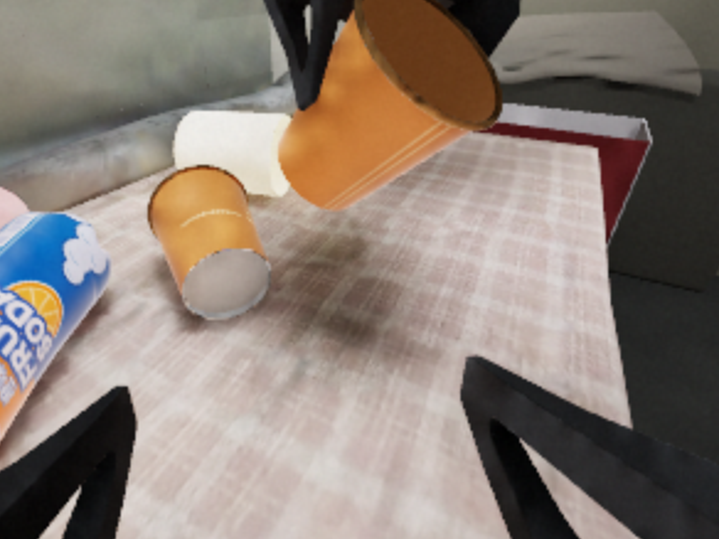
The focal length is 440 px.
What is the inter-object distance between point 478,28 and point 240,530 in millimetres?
235

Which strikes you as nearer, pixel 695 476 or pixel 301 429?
pixel 695 476

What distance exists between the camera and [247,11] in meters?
0.569

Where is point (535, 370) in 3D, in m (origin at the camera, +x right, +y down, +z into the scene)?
(0.086, 0.051, 0.251)

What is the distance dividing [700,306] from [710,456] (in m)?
0.521

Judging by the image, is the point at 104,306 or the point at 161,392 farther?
the point at 104,306

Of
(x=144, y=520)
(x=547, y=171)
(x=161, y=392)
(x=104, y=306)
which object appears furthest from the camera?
(x=547, y=171)

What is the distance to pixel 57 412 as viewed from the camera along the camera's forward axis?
0.192 m

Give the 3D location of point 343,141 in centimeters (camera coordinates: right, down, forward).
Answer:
(-0.9, -5.4, 18.2)

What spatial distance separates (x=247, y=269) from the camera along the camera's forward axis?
0.248 meters

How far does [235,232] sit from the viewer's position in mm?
238

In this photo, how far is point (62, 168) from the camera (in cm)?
33.6

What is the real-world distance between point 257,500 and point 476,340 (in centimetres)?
14.8

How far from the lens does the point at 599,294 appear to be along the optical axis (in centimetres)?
31.6

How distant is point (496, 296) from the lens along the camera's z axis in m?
0.303

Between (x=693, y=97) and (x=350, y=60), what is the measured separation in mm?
1254

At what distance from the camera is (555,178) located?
1.591 feet
